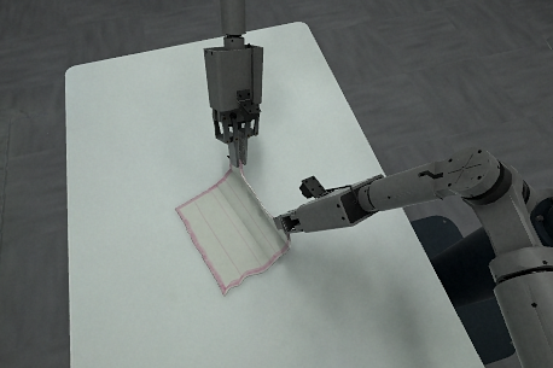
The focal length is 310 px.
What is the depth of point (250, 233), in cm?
67.1
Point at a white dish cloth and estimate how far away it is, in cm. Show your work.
Pixel: (234, 253)
Opposite edges: (196, 249), (262, 206)
Size in the image = sqrt((262 - 196)^2 + (249 - 206)^2) = 79 px
True size ≈ 17.0 cm
Distance from the camera = focal length * true size / size in the image = 310 * 17.0 / 79 = 66.7 cm
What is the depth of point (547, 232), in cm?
53.6
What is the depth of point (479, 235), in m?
0.673
